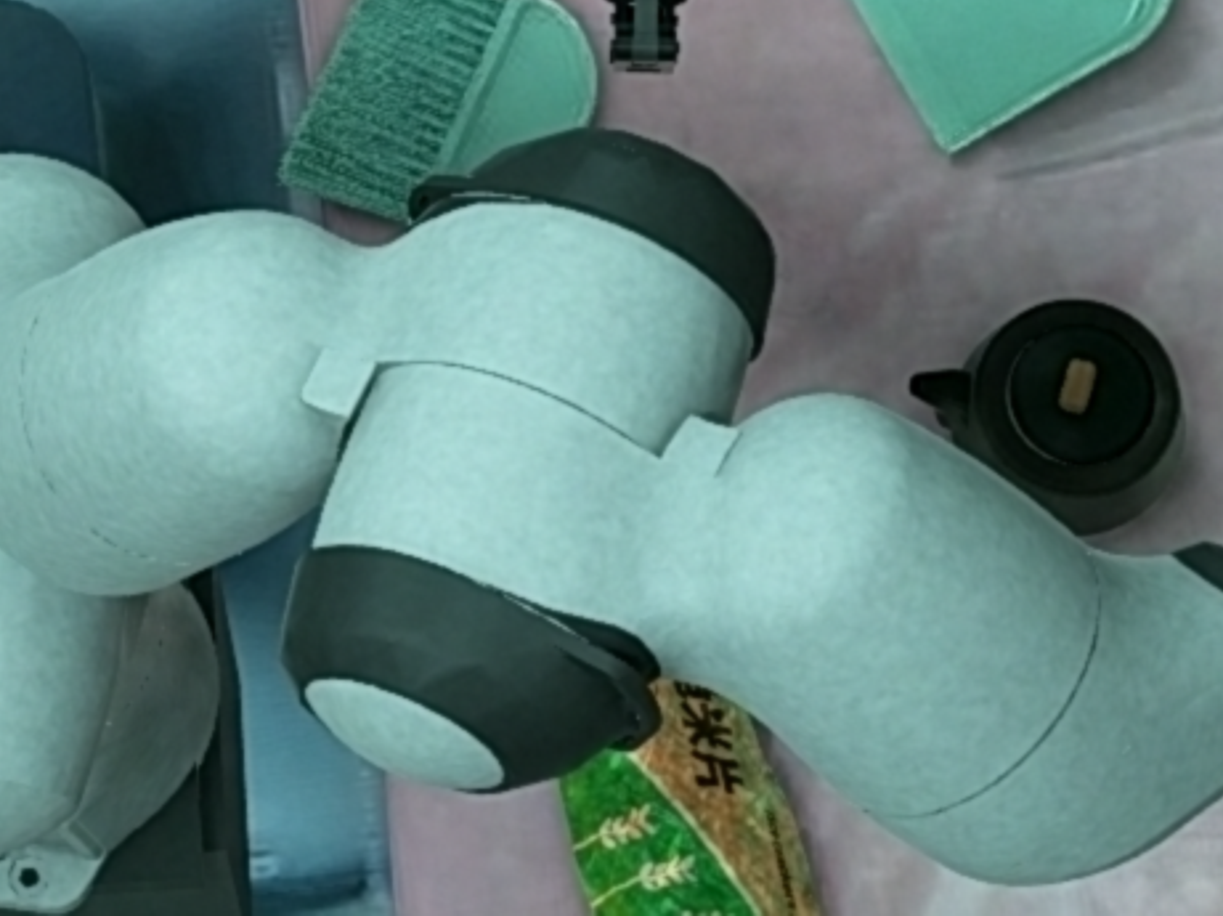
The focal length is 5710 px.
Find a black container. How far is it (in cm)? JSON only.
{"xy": [985, 418], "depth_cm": 237.3}
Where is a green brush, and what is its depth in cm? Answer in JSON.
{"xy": [478, 94], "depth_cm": 247.0}
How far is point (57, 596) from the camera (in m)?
2.014
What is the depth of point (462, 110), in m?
2.468
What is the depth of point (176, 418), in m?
1.799
